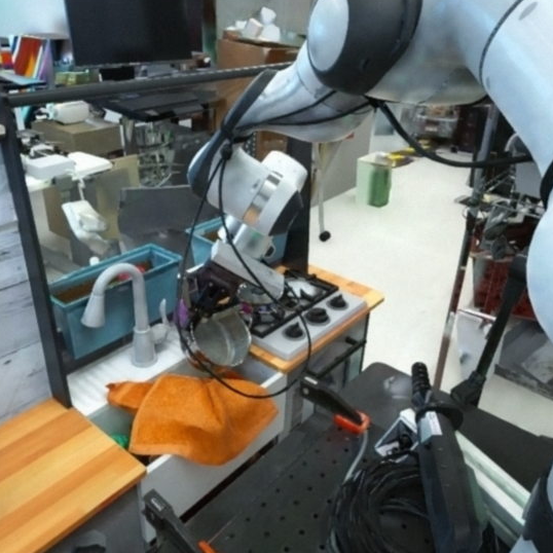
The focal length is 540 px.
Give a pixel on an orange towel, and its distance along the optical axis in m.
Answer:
(162, 407), 0.890 m

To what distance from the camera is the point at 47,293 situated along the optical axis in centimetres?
81.1

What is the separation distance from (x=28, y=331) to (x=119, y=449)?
0.238m

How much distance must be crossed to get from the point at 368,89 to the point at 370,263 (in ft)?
7.577

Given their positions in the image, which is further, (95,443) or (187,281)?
(187,281)

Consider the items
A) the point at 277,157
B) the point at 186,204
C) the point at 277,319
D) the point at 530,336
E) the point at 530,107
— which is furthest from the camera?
the point at 530,336

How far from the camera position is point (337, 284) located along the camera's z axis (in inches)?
52.81

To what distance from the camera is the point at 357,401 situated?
2.478 ft

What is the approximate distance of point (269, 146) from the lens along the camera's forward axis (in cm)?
256.7

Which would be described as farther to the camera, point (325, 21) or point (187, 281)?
point (187, 281)

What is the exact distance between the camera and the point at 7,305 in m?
0.812

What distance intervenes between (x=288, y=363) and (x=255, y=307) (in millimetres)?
139

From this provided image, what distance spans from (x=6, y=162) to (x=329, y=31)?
19.94 inches

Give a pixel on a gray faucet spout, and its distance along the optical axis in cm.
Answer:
(87, 320), 89.0 cm

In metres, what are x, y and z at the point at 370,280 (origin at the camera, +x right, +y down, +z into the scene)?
(0.447, 0.017, 2.593)

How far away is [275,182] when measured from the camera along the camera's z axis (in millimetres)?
819

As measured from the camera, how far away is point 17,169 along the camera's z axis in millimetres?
722

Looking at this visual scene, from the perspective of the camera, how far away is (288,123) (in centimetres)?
64.9

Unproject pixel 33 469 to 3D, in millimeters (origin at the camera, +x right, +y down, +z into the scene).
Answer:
(-360, 285, 792)
